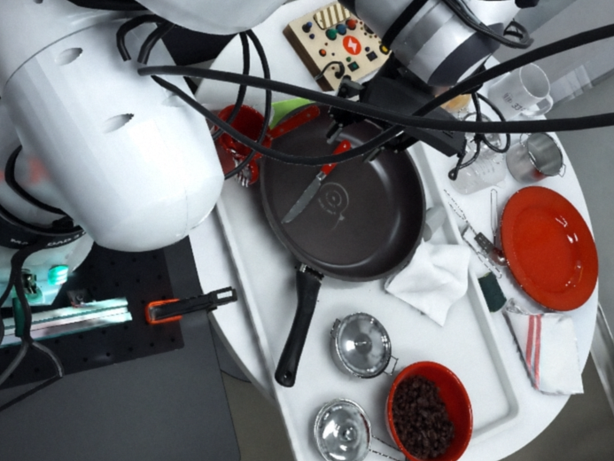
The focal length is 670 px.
Prompt: How far is the white towel at column 418, row 278 from me, looking through this camera?
Response: About 112.8 cm

Prompt: Estimate how far from the lens the steel pot at column 547, row 160 is.
Response: About 140.0 cm

Prompt: In this picture, how far from the camera is the white mug at column 527, row 82?
Response: About 141.3 cm

Prompt: Guess how far the spot at pixel column 250, row 394 is from the lens.
Response: About 175.6 cm

Prompt: Give the depth of the red bowl at column 462, row 419 relative to the camera.
Response: About 108.8 cm

Prompt: How far into the scene is the red plate at column 547, row 251, counting from the camera?
Response: About 135.8 cm

Prompt: From where the camera stands, is the red handled utensil at column 311, row 109 or the dark frying pan at column 382, row 200 closer?
Response: The red handled utensil

